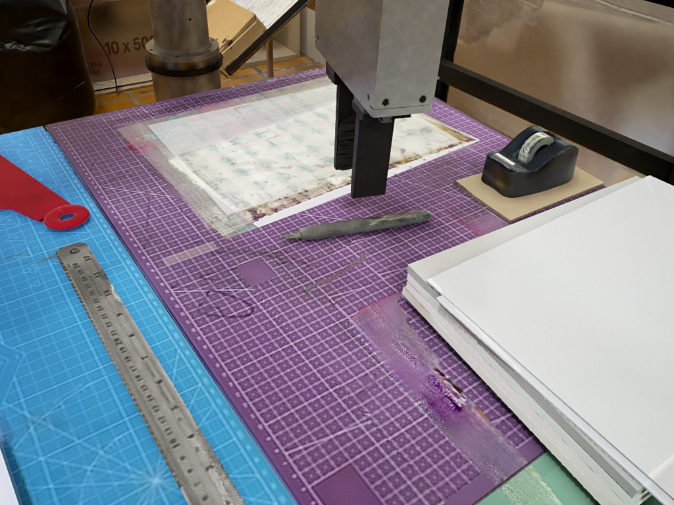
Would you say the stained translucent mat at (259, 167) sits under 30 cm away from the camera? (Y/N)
N.
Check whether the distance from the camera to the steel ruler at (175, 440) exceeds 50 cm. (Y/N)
N.
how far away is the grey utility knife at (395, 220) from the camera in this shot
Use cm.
53.1
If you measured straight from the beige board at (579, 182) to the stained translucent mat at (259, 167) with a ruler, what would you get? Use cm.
33.7
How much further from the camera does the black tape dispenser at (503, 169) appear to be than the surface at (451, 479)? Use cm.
23.1
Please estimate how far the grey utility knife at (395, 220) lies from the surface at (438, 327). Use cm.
14.1
